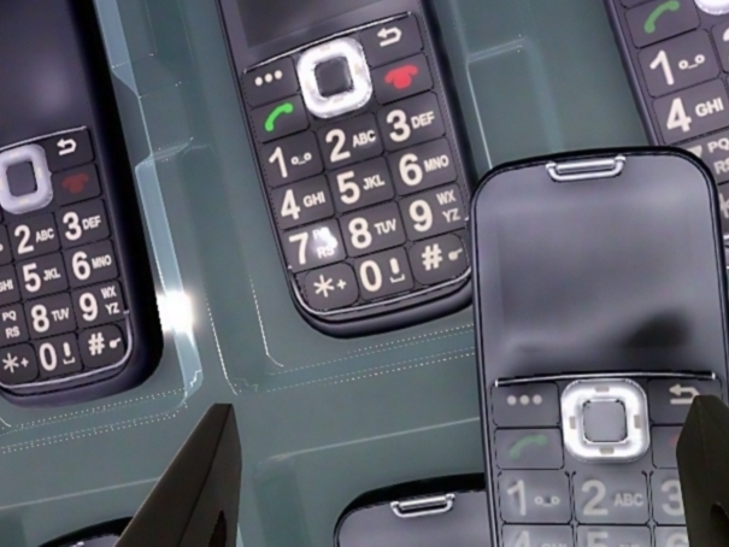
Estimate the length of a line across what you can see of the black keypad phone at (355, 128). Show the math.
Real size ≈ 7.8 cm
Edges: (328, 19), (405, 328)
Size in the image = √((405 - 328)² + (328 - 19)²) = 318 px
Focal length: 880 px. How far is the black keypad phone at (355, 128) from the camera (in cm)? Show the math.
Distance from the camera = focal length · real size / size in the image = 880 · 7.8 / 318 = 21.6 cm
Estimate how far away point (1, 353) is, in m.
0.246
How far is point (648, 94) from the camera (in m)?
0.195
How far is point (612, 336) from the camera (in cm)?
18.5
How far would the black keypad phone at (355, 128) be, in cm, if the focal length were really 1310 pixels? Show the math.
Distance from the camera = focal length · real size / size in the image = 1310 · 7.8 / 318 = 32.1 cm
